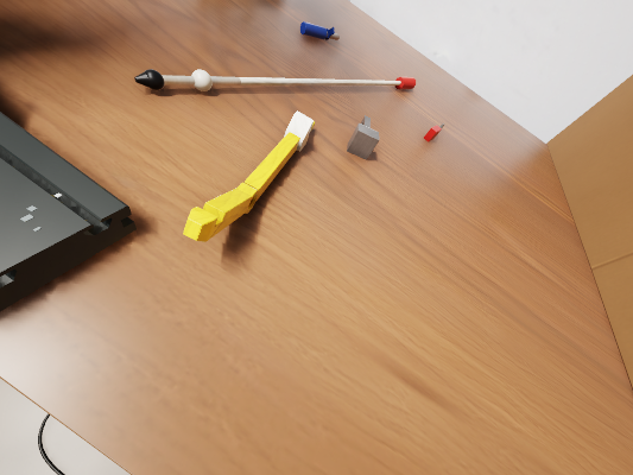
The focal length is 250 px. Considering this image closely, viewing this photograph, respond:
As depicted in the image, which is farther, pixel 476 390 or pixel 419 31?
pixel 419 31

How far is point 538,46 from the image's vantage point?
1.634ft

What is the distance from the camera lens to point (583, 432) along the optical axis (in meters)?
0.159

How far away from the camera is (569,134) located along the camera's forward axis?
0.515 m

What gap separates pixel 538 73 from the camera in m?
0.520

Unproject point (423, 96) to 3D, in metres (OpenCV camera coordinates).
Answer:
(0.187, -0.243, 0.425)

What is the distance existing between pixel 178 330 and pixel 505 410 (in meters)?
0.192

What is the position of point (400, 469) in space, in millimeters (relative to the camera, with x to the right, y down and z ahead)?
(40, 107, 114)

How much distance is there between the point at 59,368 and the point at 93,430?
25mm

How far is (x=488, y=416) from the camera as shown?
0.470 feet

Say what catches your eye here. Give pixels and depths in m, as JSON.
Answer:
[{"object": "pin", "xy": [318, 30], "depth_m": 0.373}, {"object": "rod", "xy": [406, 83], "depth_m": 0.389}]

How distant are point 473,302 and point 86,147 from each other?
275 mm

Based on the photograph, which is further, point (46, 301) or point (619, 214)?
point (619, 214)

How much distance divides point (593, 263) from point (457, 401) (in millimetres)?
317

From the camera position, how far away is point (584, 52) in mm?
470

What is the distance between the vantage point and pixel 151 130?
0.572 feet

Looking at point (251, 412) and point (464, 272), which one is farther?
point (464, 272)

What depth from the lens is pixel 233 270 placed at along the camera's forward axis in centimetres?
14.0
